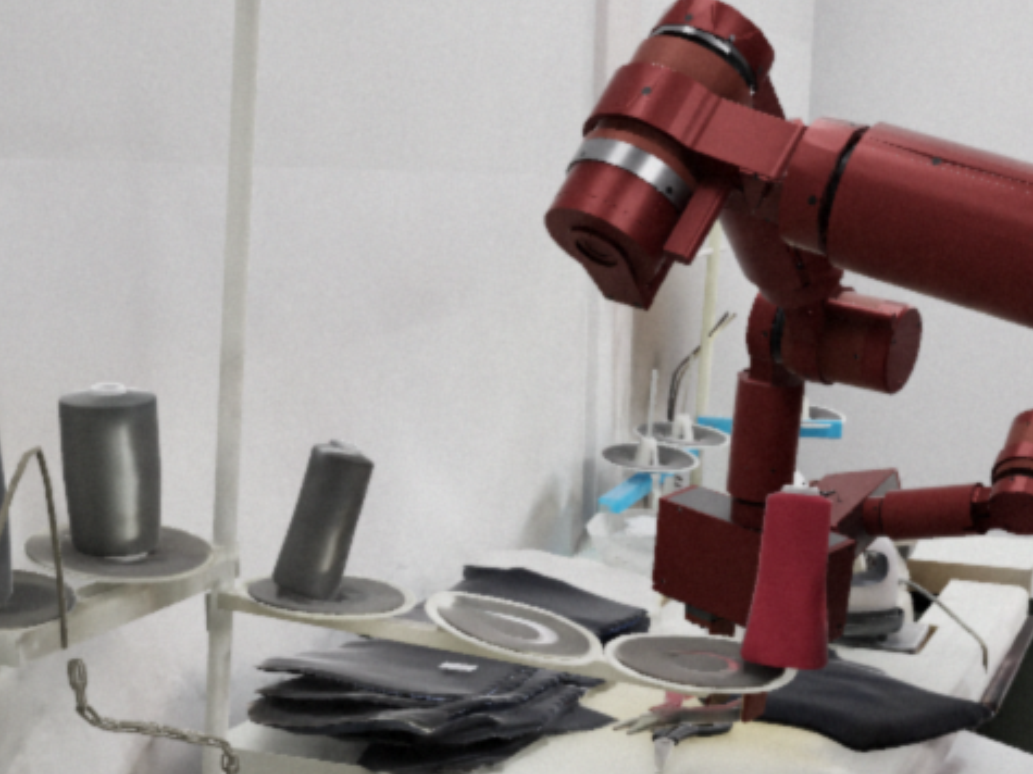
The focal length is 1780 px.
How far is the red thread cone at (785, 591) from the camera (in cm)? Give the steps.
Actual size ~ 11.3 cm
Edge pixels: (783, 667), (788, 485)
Apparent size = sqrt((788 - 783)**2 + (667 - 485)**2) = 182 px
Distance = focal length * actual size / apparent size = 1780 * 11.3 / 182 = 110.5 cm
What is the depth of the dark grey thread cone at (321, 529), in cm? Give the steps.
Actual size ~ 10.8 cm
Edge pixels: (301, 595), (349, 442)
Apparent size = sqrt((349 - 301)**2 + (595 - 442)**2) = 160 px
Distance = focal length * actual size / apparent size = 1780 * 10.8 / 160 = 120.2 cm
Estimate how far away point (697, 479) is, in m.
2.366
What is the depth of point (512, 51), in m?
1.938
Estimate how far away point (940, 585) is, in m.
2.147
